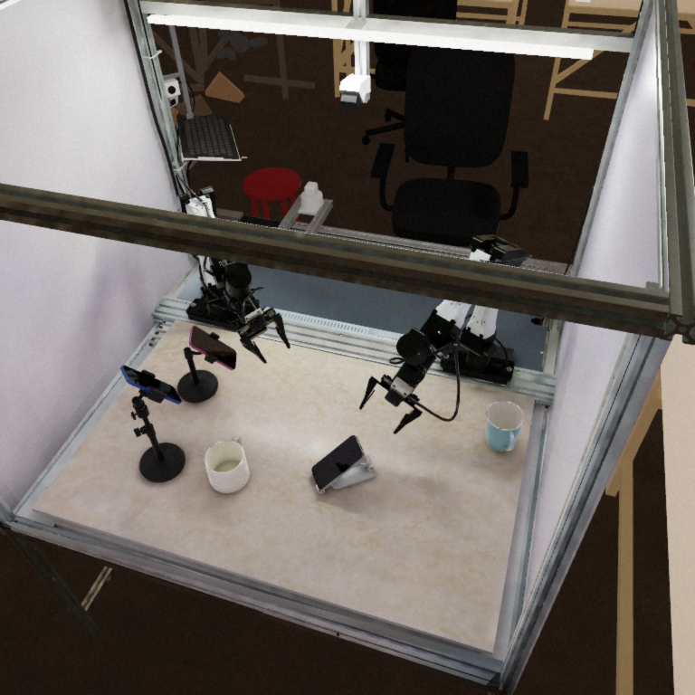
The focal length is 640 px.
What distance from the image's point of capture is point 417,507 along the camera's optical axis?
1515 millimetres

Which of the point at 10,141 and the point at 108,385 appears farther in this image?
the point at 108,385

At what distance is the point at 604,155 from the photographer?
5.042ft

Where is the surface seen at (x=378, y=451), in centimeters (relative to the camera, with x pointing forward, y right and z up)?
(163.3, 7.9, -26.2)

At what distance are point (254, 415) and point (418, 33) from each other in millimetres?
1025

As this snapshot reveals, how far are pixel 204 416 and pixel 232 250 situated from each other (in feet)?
3.737

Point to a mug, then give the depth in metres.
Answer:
[221, 455], 1.595 metres

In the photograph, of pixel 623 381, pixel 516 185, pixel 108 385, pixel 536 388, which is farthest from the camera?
pixel 516 185

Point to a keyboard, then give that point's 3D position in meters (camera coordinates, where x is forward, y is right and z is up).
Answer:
[216, 144], at (2.024, -0.411, 0.638)

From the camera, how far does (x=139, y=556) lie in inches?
58.66

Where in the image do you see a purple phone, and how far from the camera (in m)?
(205, 340), 1.670 m

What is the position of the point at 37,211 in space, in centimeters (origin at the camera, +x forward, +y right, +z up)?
(70.1, -33.7, 14.8)

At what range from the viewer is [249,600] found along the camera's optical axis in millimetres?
1408

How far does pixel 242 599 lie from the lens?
1410 mm

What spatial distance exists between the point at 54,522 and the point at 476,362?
114.3 centimetres

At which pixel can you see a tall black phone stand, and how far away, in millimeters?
(159, 466), 1594 millimeters

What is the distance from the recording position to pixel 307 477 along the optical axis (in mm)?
1583

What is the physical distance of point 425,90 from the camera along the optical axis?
9.256ft

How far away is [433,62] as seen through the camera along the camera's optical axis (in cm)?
274.9

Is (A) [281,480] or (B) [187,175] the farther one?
(B) [187,175]

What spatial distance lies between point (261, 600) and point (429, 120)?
7.307ft

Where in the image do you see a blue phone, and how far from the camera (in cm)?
(140, 377), 142.5 cm
